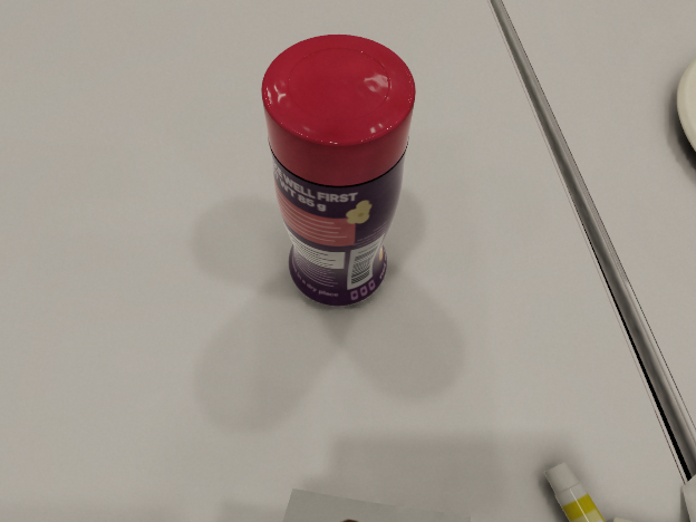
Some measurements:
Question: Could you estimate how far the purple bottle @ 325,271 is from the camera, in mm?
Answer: The camera is 246 millimeters from the purple bottle @ 325,271.

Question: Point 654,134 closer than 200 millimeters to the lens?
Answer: no

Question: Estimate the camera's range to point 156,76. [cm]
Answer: Point 156,76 sits about 34.8 centimeters away.

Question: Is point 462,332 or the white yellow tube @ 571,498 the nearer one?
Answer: Should be the white yellow tube @ 571,498.

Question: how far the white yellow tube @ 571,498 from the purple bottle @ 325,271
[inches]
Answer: Straight line: 5.3 inches.

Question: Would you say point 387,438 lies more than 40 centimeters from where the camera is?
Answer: no

